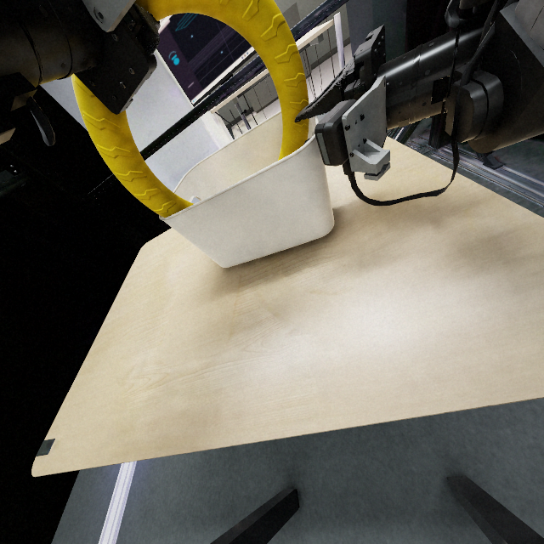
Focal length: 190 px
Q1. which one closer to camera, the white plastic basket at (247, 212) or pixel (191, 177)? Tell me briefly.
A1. It looks like the white plastic basket at (247, 212) is nearer.

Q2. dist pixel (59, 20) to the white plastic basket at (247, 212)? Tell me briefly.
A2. ~7.3 in

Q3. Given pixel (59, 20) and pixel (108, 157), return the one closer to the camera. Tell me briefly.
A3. pixel (59, 20)

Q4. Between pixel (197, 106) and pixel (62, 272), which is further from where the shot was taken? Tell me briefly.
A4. Pixel (62, 272) sits farther back.

